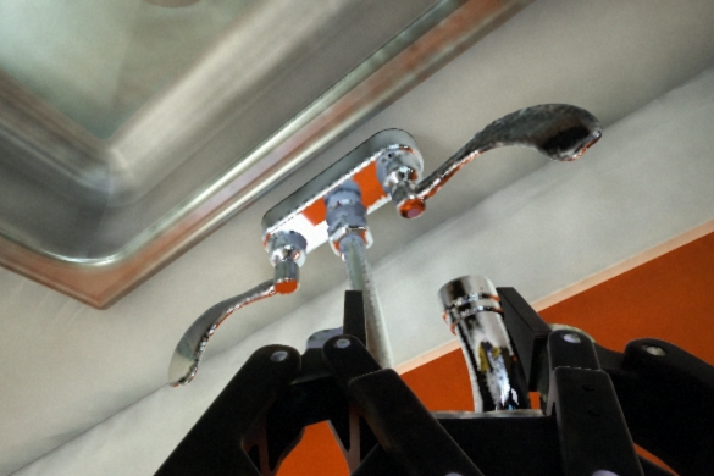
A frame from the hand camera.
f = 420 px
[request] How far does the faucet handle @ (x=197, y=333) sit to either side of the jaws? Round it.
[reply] Something like 0.14 m to the left.
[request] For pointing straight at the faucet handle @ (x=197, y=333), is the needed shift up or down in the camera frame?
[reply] It has to go down to point at the faucet handle @ (x=197, y=333).
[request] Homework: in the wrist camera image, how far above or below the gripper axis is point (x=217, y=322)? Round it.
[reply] Go 0.07 m down.
